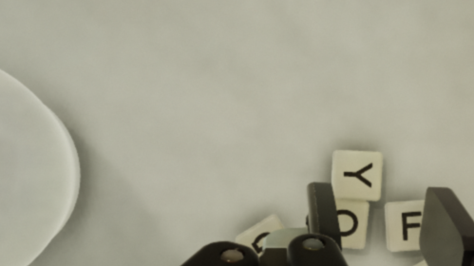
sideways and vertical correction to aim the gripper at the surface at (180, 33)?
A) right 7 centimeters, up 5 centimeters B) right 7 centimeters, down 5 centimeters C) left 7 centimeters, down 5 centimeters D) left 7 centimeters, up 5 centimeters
D)
